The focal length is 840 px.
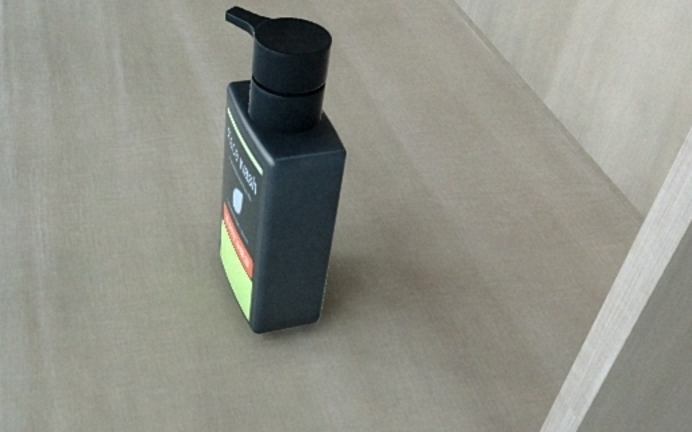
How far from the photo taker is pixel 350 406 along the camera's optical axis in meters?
0.367

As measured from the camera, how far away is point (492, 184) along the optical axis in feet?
1.675

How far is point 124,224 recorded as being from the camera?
438mm

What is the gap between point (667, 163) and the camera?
0.484 meters

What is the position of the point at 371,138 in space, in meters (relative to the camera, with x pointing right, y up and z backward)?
(0.015, 0.048, -0.532)

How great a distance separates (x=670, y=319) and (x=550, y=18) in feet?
1.091

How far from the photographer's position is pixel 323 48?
1.070 ft

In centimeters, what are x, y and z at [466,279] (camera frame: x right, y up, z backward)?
(6.1, -3.3, -44.2)

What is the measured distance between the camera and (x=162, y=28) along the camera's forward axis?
1.988 ft

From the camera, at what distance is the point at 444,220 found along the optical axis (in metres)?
0.478

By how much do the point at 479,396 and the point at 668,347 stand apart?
10.2 centimetres

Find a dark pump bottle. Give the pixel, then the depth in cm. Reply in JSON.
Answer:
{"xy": [287, 266], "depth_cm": 36.5}

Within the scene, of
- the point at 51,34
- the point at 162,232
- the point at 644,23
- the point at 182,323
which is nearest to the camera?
the point at 182,323

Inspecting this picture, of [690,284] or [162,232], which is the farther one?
[162,232]

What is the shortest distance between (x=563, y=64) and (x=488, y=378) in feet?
0.844

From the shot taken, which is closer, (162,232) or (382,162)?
(162,232)

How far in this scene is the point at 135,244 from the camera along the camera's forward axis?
16.83 inches
